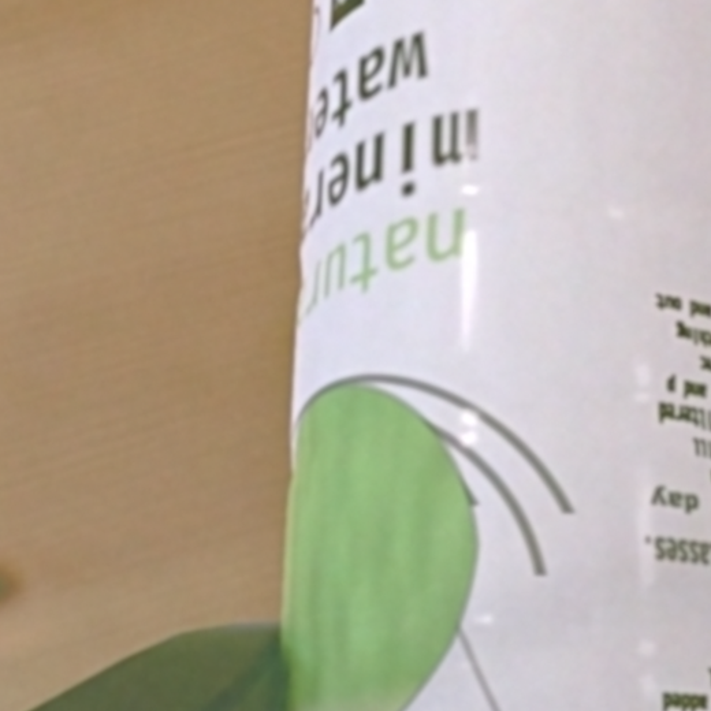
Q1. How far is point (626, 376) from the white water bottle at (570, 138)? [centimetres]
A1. 2.7 centimetres.

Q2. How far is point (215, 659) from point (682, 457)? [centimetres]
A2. 5.3 centimetres.

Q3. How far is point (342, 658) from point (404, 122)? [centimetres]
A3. 5.9 centimetres.

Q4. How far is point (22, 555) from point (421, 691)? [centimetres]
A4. 11.1 centimetres.

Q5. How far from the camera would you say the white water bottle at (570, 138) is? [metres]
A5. 0.162 metres.

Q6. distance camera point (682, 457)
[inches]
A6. 6.0 inches.

